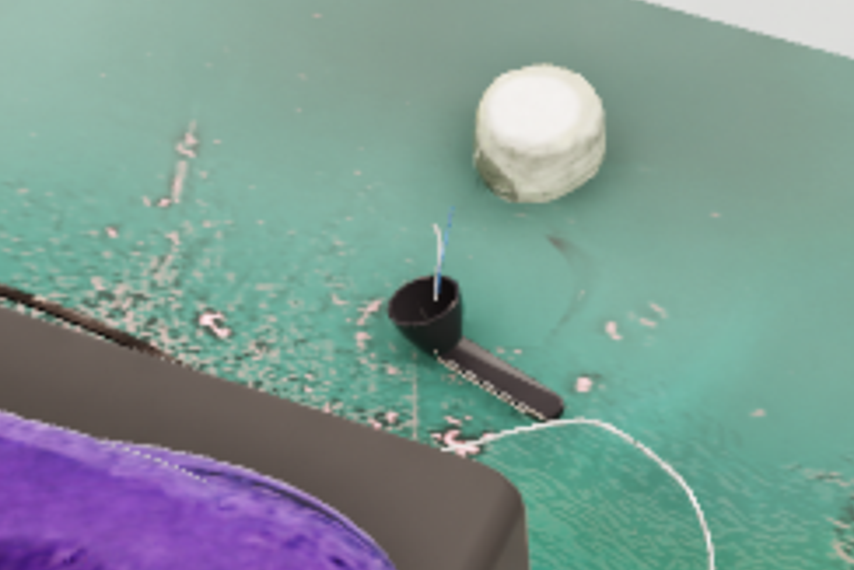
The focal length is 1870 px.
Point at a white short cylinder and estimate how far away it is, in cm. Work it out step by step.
Position in the image: (561, 138)
Edges: (539, 67), (539, 201)
Size in pixels = 201 - 67 = 134 px
Real size ~ 2.7 cm
Distance = focal length * real size / size in pixels = 1870 * 2.7 / 134 = 37.7 cm
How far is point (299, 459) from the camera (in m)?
0.175
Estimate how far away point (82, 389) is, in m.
0.181
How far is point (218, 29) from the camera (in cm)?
38.8
